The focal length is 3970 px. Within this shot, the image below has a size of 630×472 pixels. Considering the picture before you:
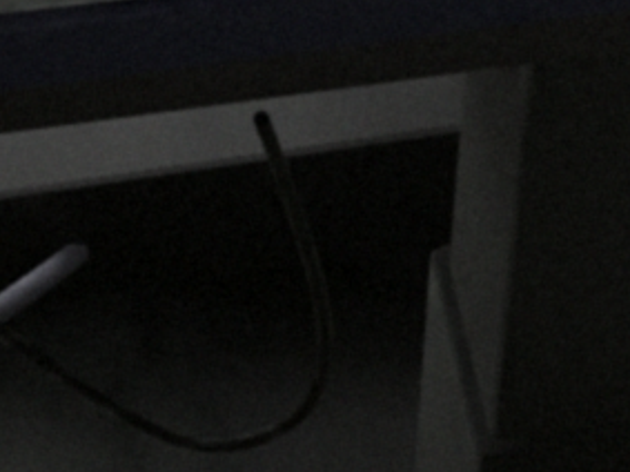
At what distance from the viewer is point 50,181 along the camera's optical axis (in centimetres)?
159.9

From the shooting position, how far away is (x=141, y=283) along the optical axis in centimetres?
166.8

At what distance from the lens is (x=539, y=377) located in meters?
1.194

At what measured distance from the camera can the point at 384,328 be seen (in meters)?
1.668

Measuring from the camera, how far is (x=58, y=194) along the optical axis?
1.599 meters

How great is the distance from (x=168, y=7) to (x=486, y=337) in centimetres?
43.6

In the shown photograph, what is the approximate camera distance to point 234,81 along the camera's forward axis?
0.802 metres

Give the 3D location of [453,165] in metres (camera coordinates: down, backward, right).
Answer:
(-0.029, -1.635, 0.057)

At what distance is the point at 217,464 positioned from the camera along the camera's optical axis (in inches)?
64.27

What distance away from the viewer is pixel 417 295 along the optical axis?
1.677 metres

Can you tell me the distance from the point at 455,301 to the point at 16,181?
38.7cm

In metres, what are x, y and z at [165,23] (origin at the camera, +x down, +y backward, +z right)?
(-0.042, -0.781, -0.029)

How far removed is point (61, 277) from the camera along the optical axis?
1.608 meters

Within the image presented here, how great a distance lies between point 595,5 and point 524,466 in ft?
1.460

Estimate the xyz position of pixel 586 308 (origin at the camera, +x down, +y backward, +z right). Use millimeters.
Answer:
(21, -1164, 80)
